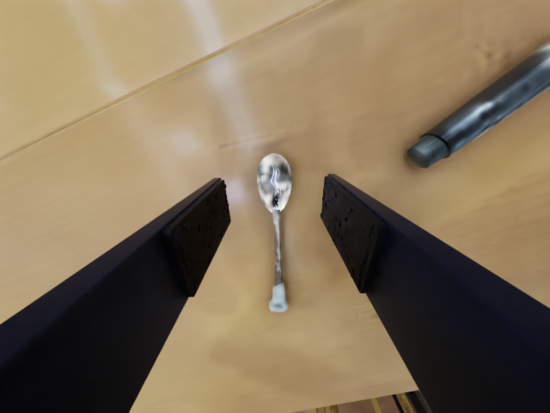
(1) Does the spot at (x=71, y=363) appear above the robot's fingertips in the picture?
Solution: No.
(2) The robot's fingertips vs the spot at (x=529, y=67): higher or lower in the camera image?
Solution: In the camera image, the robot's fingertips appear lower than the spot at (x=529, y=67).
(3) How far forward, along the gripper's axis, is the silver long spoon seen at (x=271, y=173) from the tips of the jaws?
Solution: That'd be 35 millimetres.
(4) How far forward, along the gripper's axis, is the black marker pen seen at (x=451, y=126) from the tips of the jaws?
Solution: That'd be 21 millimetres.
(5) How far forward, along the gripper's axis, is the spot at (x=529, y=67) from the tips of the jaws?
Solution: That'd be 23 millimetres.
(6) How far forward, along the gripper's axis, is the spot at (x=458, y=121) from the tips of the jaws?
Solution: That'd be 21 millimetres.
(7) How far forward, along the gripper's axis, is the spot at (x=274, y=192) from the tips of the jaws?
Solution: That'd be 34 millimetres.
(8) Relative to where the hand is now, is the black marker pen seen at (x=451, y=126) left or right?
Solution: Right.
